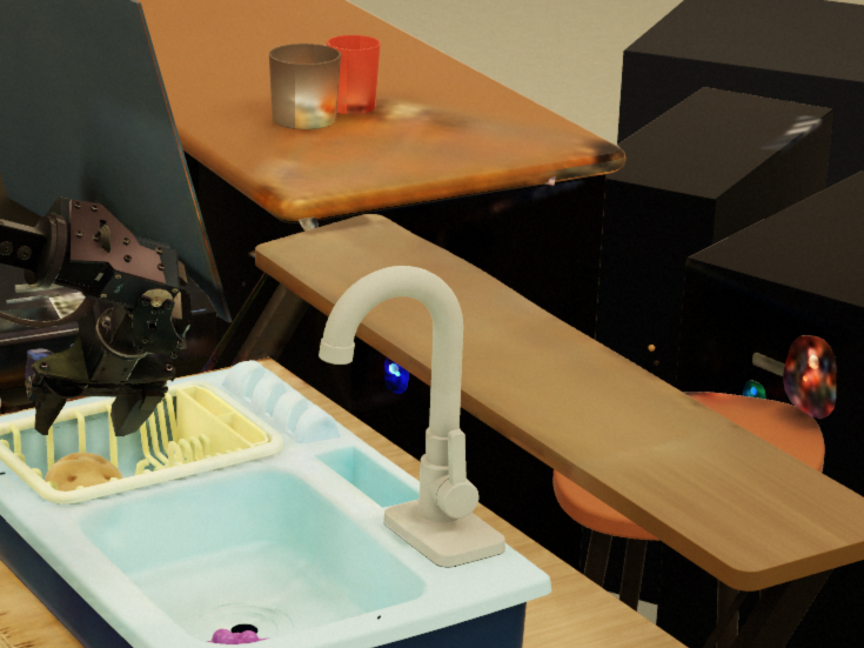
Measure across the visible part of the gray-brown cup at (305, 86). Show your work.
Physical size ≈ 7.4 cm
Endpoints: (270, 86), (338, 86)
Apparent size = 338 − 270 = 68 px
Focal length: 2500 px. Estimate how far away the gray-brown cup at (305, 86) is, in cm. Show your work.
Depth = focal length × physical size / apparent size = 2500 × 7.4 / 68 = 272.1 cm
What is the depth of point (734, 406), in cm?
272.4
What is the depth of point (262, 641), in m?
1.486
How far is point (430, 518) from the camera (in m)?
1.609
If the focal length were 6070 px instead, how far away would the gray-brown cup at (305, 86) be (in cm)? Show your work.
Depth = focal length × physical size / apparent size = 6070 × 7.4 / 68 = 660.6 cm
